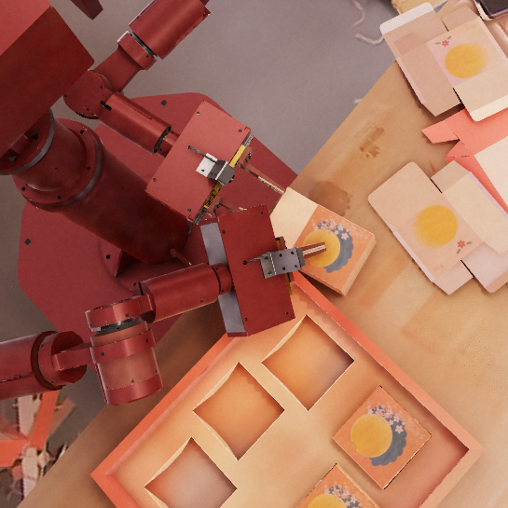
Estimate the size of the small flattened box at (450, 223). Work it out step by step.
Actual size ≈ 20.0 cm
Endpoints: (404, 166), (501, 286)
Size in the image = √((501 - 404)² + (286 - 166)²) = 154 px
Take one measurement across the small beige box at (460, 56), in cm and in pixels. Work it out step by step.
Actual size ≈ 13.0 cm
Endpoints: (411, 85), (493, 37)
Size in the image = √((493 - 411)² + (85 - 37)²) = 95 px
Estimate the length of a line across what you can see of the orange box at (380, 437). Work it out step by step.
Actual size ≈ 8.4 cm
Endpoints: (357, 462), (406, 411)
Size in the image = √((406 - 357)² + (462 - 411)²) = 71 px
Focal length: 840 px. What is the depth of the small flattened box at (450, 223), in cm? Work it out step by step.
Depth = focal length · actual size / size in the image = 840 · 20.0 / 154 = 109.1 cm
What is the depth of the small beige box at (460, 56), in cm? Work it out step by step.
Depth = focal length · actual size / size in the image = 840 · 13.0 / 95 = 114.9 cm
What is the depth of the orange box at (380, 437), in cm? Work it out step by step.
Depth = focal length · actual size / size in the image = 840 · 8.4 / 71 = 99.4 cm
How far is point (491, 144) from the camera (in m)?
1.11
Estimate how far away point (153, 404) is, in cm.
110.9
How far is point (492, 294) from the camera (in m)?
1.07
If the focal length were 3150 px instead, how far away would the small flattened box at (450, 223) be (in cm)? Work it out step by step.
Depth = focal length · actual size / size in the image = 3150 · 20.0 / 154 = 409.1 cm
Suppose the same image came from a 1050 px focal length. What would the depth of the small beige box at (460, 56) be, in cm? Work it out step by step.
Depth = focal length · actual size / size in the image = 1050 · 13.0 / 95 = 143.7 cm
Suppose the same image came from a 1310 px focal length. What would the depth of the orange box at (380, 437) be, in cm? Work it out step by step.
Depth = focal length · actual size / size in the image = 1310 · 8.4 / 71 = 155.0 cm
